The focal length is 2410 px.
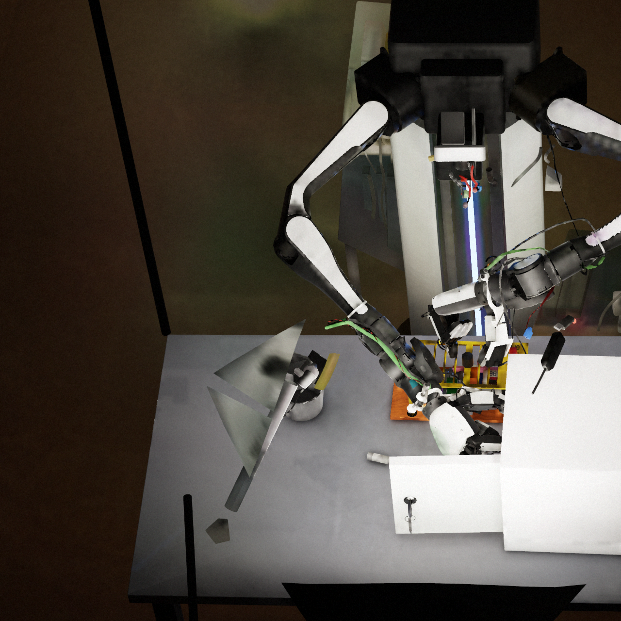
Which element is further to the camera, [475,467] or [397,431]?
[397,431]

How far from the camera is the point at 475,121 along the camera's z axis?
14.448 ft

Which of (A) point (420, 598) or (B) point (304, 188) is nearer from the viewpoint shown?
(A) point (420, 598)

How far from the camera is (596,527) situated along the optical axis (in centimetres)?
417.6

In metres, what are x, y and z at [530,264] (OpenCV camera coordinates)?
(0.385, -0.080, 4.217)

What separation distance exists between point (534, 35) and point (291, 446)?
874 millimetres

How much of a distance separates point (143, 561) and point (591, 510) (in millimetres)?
808

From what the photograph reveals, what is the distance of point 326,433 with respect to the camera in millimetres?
4469

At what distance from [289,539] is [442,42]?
3.073 ft

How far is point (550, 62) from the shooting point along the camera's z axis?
14.433 ft

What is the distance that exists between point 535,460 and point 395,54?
0.812 metres

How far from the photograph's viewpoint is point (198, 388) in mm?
4566

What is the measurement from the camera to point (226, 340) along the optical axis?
463.6cm

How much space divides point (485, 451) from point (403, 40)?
761 millimetres

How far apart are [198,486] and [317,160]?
0.636 metres

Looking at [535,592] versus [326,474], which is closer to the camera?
[535,592]

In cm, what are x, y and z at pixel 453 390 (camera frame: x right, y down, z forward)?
(26.5, 14.7, 445.6)

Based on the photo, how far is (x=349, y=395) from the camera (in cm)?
452.2

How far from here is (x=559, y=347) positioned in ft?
13.495

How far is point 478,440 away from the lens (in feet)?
13.695

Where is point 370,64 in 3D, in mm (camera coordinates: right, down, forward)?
(110, -452, 4440)
